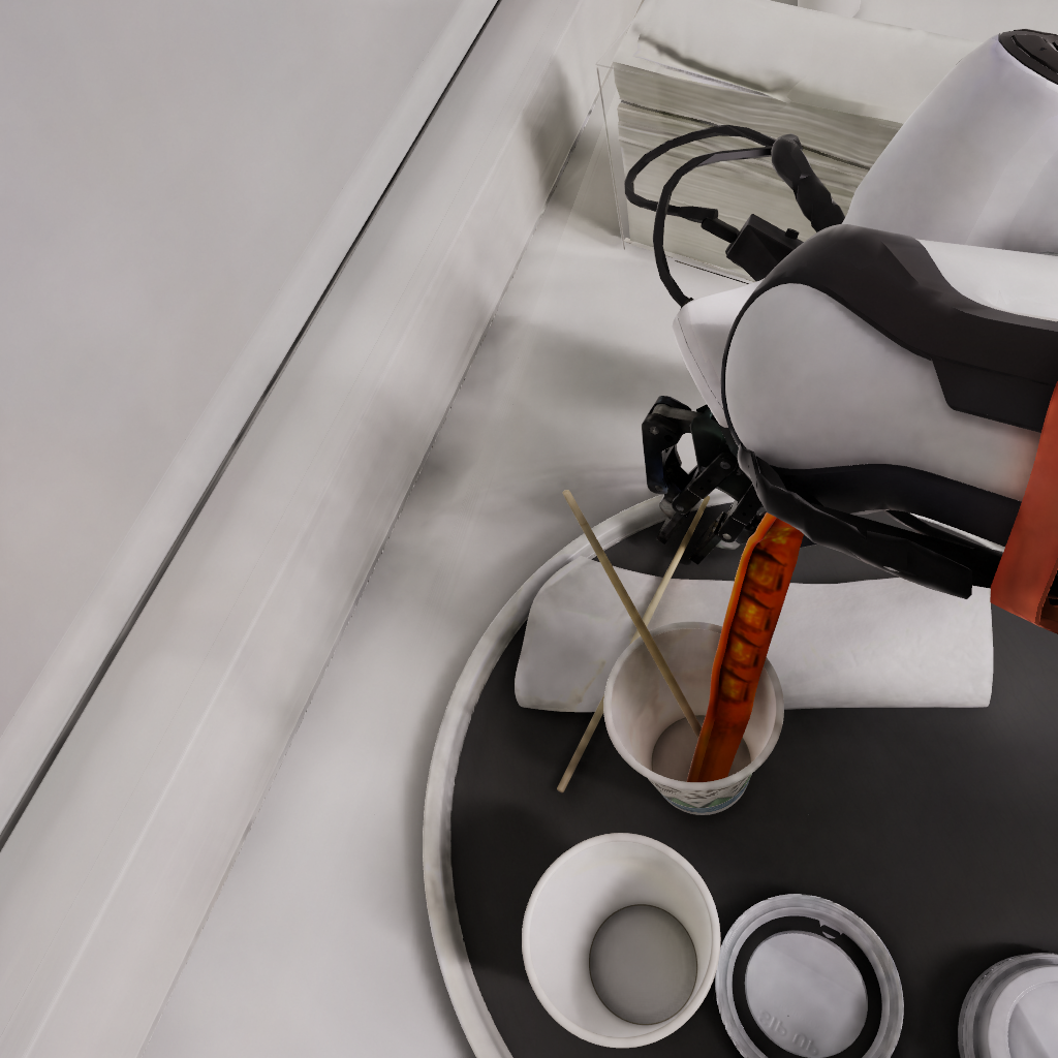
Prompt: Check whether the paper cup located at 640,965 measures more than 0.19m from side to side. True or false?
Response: False

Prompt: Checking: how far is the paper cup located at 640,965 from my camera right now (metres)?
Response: 0.500m

